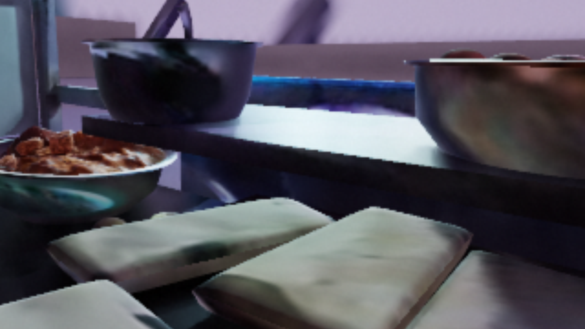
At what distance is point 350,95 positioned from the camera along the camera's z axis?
0.799 meters

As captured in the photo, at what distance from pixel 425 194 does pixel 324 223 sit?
0.306 feet

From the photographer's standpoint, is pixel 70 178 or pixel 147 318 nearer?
pixel 147 318

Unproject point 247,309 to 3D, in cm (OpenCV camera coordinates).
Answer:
(-2.0, 6.3, 20.2)

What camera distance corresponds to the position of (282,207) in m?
0.330

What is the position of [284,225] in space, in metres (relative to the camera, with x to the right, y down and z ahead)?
(-0.006, 0.039, 0.295)

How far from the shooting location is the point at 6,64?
42.73 inches

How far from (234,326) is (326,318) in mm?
49

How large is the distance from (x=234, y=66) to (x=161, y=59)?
9.0 centimetres

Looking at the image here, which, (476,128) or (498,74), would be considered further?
(476,128)

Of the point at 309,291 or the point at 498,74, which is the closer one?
the point at 309,291

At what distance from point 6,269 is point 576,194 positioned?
618mm

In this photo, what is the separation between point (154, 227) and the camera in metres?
0.281

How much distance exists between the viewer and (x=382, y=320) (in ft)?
0.634

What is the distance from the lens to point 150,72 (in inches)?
19.75

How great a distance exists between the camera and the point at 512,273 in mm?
255

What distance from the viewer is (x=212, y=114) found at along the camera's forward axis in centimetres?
55.0

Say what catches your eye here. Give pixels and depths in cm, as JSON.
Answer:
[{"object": "packet", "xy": [372, 286], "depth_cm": 21.6}, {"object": "metal food bowl", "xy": [68, 201], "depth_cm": 68.2}, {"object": "large dark pot", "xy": [211, 77], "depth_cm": 52.5}]
